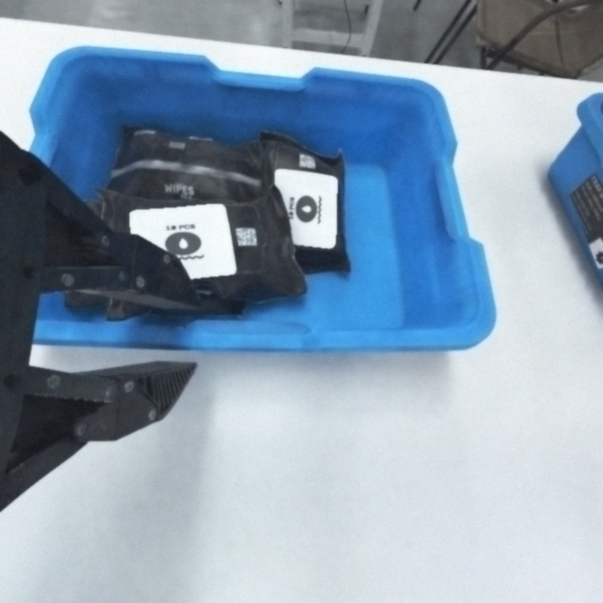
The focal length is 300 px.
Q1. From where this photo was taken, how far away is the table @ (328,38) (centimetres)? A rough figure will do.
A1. About 97 cm.

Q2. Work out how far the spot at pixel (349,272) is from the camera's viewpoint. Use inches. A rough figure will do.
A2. Close to 10 in.

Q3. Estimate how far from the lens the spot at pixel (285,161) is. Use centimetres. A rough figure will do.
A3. Around 26 cm.

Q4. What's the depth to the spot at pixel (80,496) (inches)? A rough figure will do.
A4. I'd estimate 8 in.

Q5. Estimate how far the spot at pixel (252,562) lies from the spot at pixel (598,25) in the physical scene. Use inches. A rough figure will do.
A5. Around 71 in, point to point.

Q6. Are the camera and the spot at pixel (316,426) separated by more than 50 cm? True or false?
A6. false

